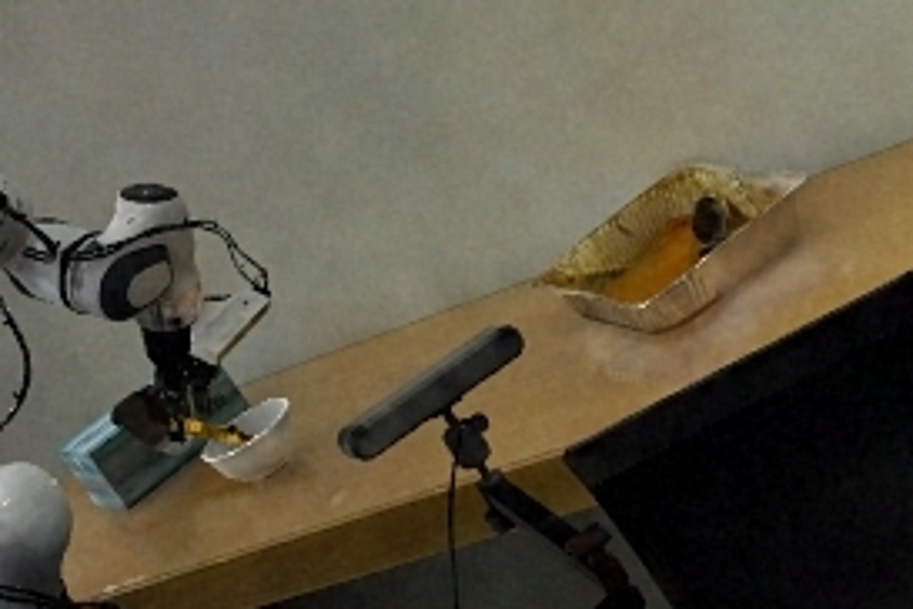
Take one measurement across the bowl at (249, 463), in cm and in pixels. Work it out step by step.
True size ≈ 11.4 cm
Edges: (217, 471), (293, 420)
Apparent size = √((293 − 217)² + (471 − 420)²) = 92 px
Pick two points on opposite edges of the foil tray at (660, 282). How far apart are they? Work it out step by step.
True size ≈ 29.7 cm
Edges: (588, 317), (779, 170)
Apparent size = √((779 − 588)² + (317 − 170)²) = 241 px
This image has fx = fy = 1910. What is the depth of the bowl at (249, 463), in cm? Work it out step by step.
Depth = focal length × true size ÷ apparent size = 1910 × 11.4 ÷ 92 = 236.7 cm
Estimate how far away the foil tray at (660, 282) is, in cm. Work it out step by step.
Depth = focal length × true size ÷ apparent size = 1910 × 29.7 ÷ 241 = 235.4 cm
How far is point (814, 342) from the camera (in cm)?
170.2
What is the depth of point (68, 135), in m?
2.77
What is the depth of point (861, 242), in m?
2.21
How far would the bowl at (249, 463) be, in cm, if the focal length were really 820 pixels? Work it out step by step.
Depth = focal length × true size ÷ apparent size = 820 × 11.4 ÷ 92 = 101.6 cm
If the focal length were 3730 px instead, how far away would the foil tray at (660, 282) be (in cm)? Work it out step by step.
Depth = focal length × true size ÷ apparent size = 3730 × 29.7 ÷ 241 = 459.7 cm
